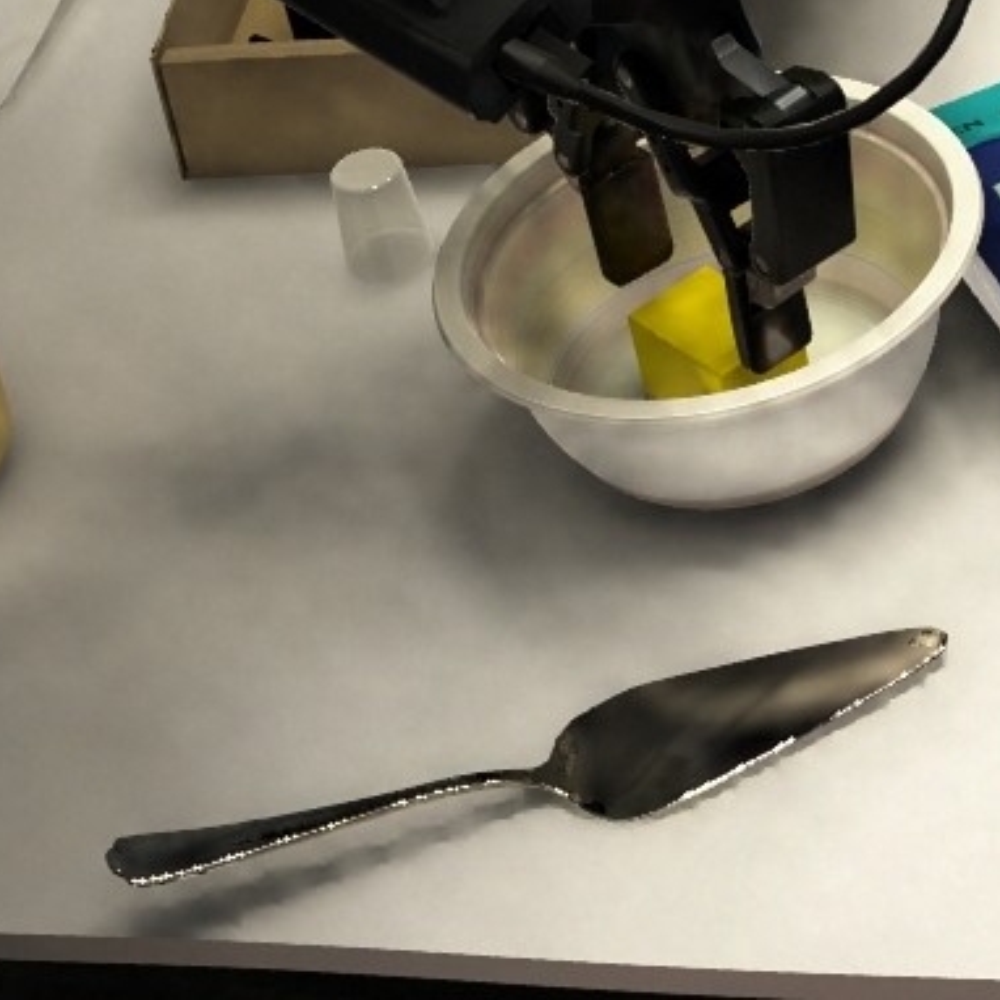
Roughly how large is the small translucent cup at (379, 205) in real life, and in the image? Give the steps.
Real size ≈ 3.9 cm
Edge pixels: (368, 149), (394, 279)
Size in pixels = √((394 − 368)² + (279 − 149)²) = 133 px
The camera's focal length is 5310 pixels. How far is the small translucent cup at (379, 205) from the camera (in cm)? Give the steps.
Depth = focal length × real size ÷ size in pixels = 5310 × 3.9 ÷ 133 = 155.7 cm
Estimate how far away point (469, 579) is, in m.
1.469
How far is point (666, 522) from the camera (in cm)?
147.6
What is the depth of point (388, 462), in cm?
151.6
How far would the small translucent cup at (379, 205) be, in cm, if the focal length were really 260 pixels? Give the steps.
Depth = focal length × real size ÷ size in pixels = 260 × 3.9 ÷ 133 = 7.6 cm
